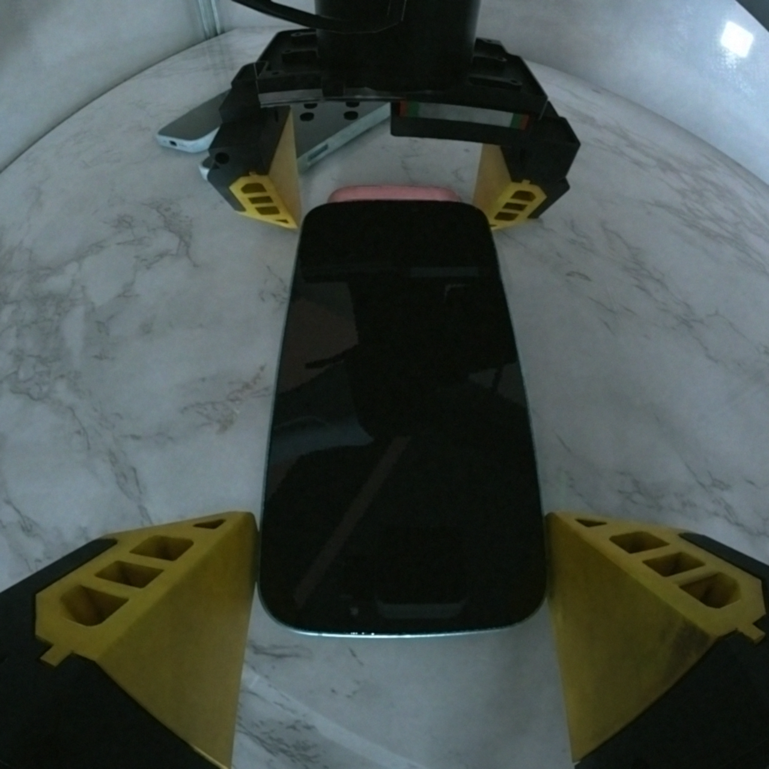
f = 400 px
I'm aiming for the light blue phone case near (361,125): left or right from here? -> Left
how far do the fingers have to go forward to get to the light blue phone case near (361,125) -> About 22.9 centimeters
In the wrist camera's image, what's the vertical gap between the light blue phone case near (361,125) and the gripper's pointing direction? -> Up 14.6 centimeters
